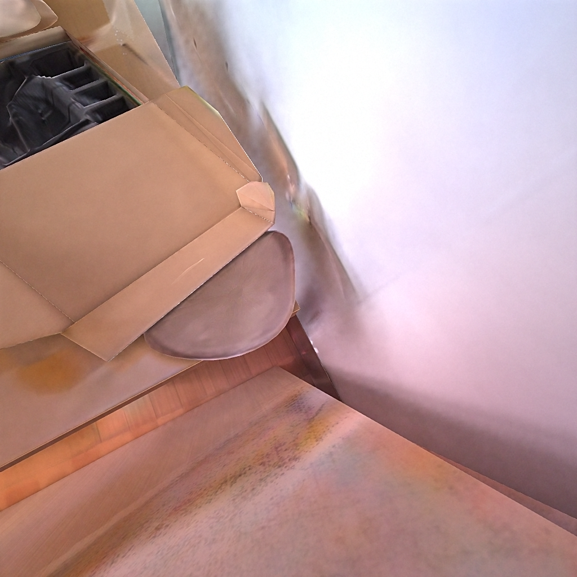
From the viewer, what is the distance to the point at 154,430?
1001 millimetres

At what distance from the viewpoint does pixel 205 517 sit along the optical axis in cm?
36.7

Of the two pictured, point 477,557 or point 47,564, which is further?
point 47,564

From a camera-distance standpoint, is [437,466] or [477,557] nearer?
[477,557]

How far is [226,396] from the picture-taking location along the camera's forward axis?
101.2 cm

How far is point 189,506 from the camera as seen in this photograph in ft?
1.351

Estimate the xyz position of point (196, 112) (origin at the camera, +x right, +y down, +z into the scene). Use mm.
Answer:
(-171, -328, 500)

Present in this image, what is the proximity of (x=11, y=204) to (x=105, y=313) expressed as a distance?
219mm

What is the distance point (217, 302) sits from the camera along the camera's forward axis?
43.4 centimetres

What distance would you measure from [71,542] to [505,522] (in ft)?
2.176

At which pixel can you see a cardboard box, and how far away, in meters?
(161, 196), 0.475 meters

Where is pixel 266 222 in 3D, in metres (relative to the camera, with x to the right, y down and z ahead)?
(-0.040, -0.121, 0.489)

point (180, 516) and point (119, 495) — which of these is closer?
point (180, 516)

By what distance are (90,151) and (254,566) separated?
2.021 ft

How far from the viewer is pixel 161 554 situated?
0.336 meters

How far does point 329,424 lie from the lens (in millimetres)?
459

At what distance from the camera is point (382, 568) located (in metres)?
0.207

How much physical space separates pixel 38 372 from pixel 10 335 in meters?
0.074
